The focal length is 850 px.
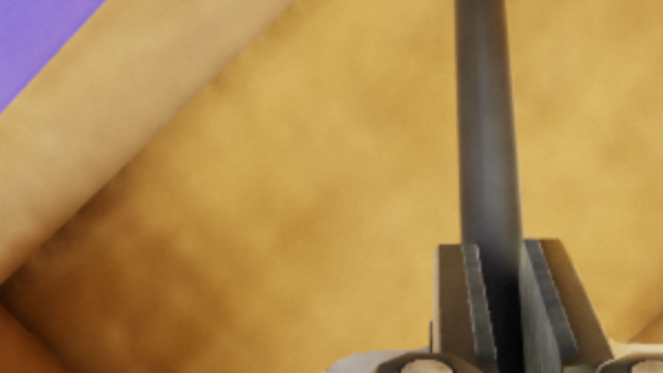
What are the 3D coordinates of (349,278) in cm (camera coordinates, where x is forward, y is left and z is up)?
(27.8, -0.6, -3.0)

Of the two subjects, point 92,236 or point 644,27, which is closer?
point 644,27

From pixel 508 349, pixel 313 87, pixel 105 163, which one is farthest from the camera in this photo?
pixel 313 87

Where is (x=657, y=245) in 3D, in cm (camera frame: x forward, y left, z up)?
(27.0, -10.6, -1.9)

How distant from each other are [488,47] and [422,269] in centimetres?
14.1

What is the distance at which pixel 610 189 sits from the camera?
10.55 inches

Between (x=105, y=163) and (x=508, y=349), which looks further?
(x=105, y=163)

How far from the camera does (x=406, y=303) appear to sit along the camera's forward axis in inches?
10.95

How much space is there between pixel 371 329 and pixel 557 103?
95 mm

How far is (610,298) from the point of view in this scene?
0.897 feet

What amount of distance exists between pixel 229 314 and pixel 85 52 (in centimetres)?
15.0

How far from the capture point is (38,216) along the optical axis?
234 mm

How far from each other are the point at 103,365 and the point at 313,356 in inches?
2.72

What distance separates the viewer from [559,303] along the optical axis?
9.8 centimetres

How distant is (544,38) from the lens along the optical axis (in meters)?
0.26

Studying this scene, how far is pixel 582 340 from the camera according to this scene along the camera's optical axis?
0.294ft

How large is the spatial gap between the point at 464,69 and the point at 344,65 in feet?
0.41

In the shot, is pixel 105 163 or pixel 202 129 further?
pixel 202 129

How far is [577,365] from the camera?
0.09 meters

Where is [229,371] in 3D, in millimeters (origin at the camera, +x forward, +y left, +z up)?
(286, 33, -61)

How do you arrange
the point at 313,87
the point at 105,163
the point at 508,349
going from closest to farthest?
the point at 508,349
the point at 105,163
the point at 313,87

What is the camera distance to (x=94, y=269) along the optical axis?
28.3 cm

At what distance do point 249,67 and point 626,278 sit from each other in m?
0.14
